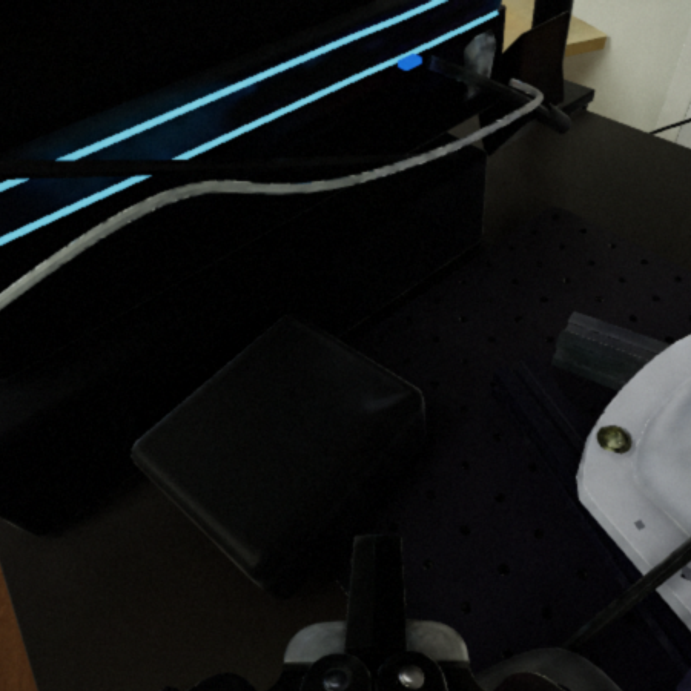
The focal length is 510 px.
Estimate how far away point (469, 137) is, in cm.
29.1
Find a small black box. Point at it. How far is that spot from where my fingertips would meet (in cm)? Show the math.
Where the fingertips would meet: pixel (378, 565), depth ≈ 13.3 cm
Small black box: pixel (223, 458), depth ≈ 23.5 cm
Forward = object depth − fingertip depth = 23.5 − 13.3 = 10.2 cm
Right of the fingertips ≈ -7.3 cm
Down from the fingertips ≈ -1.0 cm
Total distance = √(forward² + right² + down²) = √(10.2² + (-7.3)² + (-1.0)²) = 12.6 cm
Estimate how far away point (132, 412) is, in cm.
27.5
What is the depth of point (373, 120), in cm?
31.1
